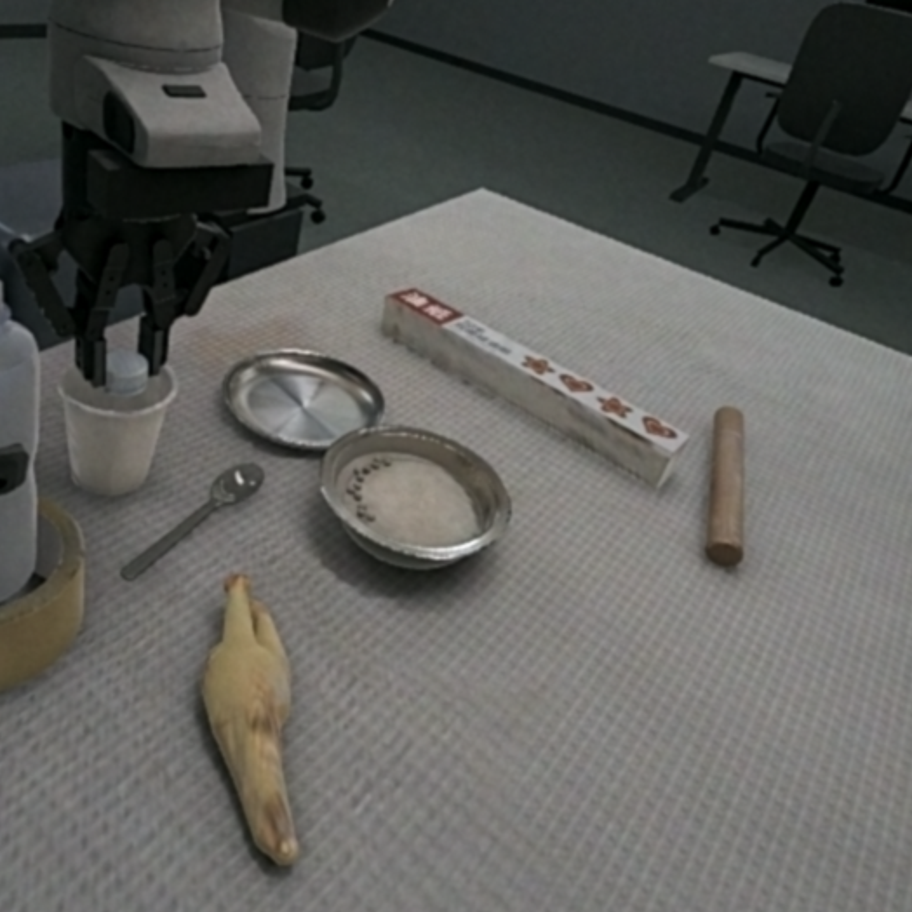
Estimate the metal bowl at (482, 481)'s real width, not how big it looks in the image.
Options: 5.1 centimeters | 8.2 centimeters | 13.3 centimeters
13.3 centimeters
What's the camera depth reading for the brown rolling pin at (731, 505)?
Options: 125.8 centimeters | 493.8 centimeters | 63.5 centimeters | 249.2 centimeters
63.5 centimeters
